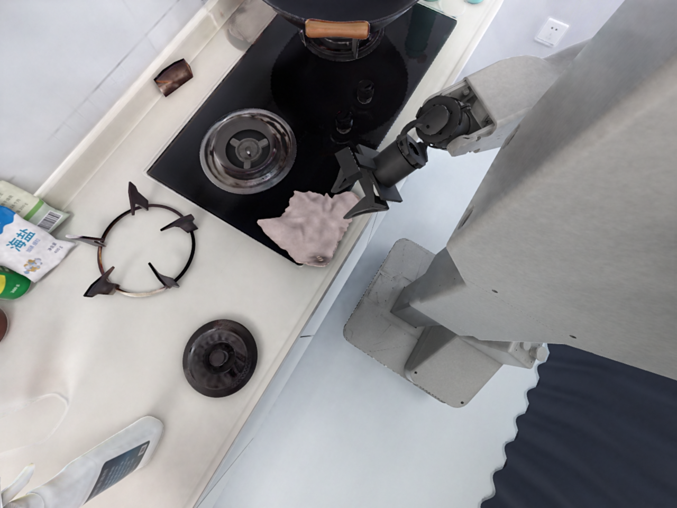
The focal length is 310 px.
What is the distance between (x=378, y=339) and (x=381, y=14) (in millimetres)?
1027

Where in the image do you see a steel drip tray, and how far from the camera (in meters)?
(231, 125), 0.716 meters

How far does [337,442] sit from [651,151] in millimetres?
1506

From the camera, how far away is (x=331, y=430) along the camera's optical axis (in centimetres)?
137.6

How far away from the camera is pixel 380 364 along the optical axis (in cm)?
144.4

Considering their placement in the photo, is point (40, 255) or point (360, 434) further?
point (360, 434)

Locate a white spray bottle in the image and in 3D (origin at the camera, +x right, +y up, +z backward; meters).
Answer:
[71, 491], at (-0.331, -0.295, -0.388)

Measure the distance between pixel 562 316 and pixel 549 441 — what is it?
44.60 inches

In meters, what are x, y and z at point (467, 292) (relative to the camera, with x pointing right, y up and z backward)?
(0.188, -0.056, -0.455)

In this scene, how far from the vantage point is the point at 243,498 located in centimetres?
131.3

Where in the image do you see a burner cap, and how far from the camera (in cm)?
[208,361], 59.1 cm

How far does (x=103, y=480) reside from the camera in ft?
1.45

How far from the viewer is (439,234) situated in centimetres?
159.9

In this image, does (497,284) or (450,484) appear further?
(450,484)

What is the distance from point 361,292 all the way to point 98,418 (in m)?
1.11

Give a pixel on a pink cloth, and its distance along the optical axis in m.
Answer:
(320, 227), 0.631 m

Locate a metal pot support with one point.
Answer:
[102,288]

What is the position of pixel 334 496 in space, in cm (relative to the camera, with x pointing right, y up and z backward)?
(-1.7, -102.1, -131.5)

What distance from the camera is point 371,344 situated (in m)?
1.23

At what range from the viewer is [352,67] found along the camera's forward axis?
2.482ft

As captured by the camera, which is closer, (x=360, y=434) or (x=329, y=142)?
(x=329, y=142)

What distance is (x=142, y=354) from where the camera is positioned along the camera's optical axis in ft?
1.97
